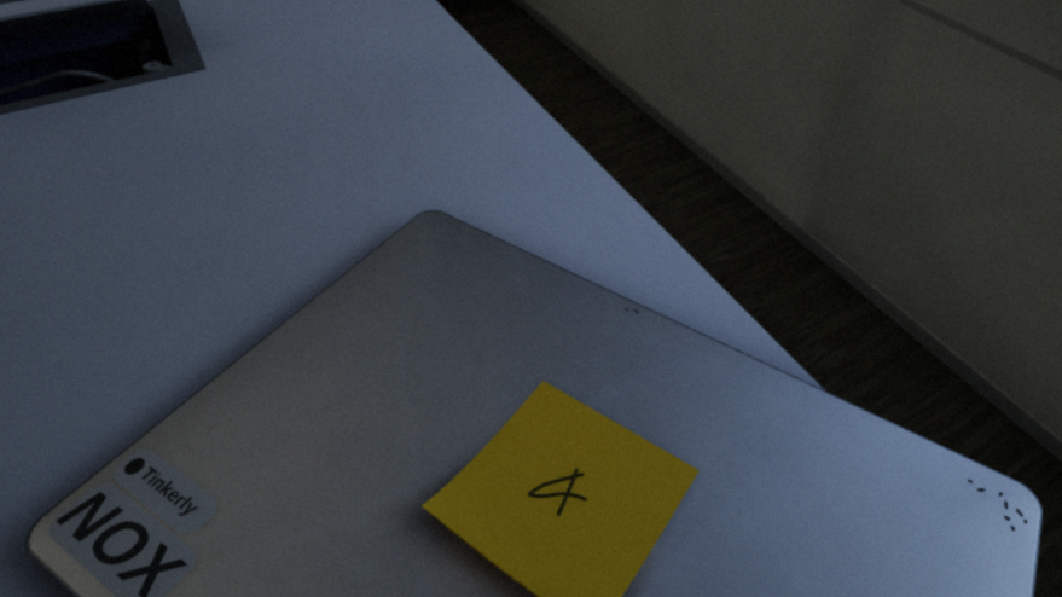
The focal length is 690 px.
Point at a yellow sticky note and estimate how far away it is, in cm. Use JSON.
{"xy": [556, 514], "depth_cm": 25.8}
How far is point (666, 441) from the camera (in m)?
0.285
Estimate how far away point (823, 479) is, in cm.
27.6
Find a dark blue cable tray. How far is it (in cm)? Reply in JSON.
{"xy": [25, 68], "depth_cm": 57.9}
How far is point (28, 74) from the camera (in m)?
0.582
